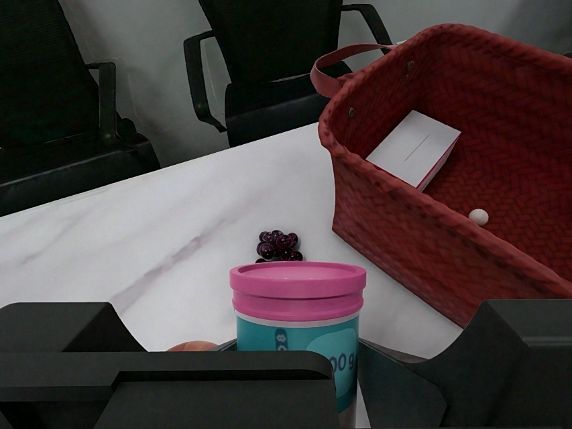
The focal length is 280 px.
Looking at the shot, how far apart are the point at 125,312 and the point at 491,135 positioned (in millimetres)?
542

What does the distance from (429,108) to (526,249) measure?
0.23m

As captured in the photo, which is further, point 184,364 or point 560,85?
point 560,85

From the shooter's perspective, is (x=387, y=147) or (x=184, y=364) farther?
(x=387, y=147)

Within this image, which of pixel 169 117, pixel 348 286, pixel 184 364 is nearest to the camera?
pixel 184 364

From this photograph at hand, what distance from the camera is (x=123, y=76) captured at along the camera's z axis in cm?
102.7

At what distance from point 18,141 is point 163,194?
2.687 feet

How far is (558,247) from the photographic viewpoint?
0.34m

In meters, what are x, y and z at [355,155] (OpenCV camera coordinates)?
(0.060, -0.050, 0.235)

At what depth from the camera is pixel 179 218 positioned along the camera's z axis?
0.44 meters

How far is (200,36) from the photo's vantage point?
797 mm

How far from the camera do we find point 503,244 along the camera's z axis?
0.608ft

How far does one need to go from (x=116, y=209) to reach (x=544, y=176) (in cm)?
62.0

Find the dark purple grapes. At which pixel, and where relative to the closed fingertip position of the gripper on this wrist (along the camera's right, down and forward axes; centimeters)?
(272, 240), offset (-2.2, -3.7, 22.3)

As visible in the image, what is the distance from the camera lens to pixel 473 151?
15.84 inches

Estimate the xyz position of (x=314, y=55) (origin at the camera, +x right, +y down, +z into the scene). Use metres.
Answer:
(0.100, -0.550, 0.970)

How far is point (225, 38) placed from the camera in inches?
32.85

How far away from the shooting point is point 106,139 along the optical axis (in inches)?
27.37
